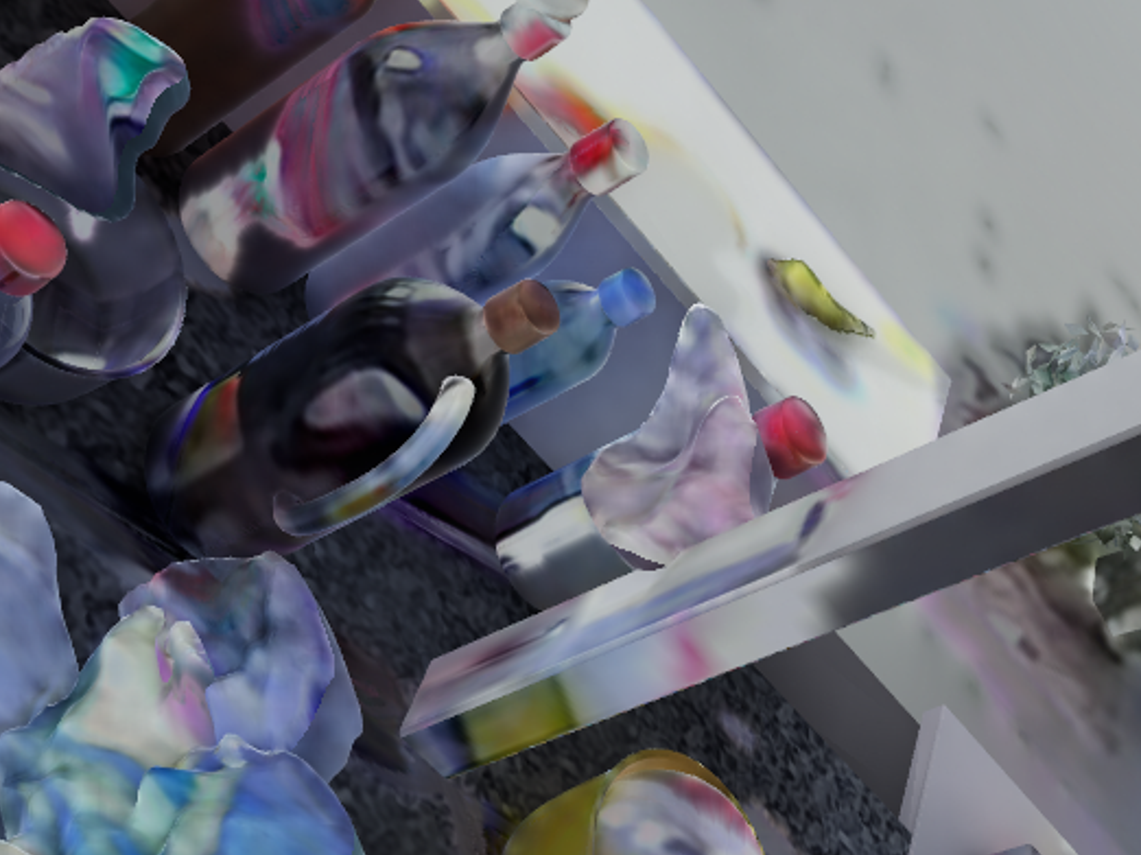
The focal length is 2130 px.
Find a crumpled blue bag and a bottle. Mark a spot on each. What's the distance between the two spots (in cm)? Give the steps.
Crumpled blue bag: pixel (125, 738), depth ~ 101.3 cm
Bottle: pixel (333, 154), depth ~ 113.1 cm
Offset in the image plane ~ 31.3 cm
Depth offset = 113.1 - 101.3 = 11.8 cm
Distance = sqrt(offset in the image plane**2 + depth offset**2) = sqrt(31.3**2 + 11.8**2) = 33.5 cm
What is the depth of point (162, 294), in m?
1.113
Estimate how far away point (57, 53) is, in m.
1.027
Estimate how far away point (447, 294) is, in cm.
104.0
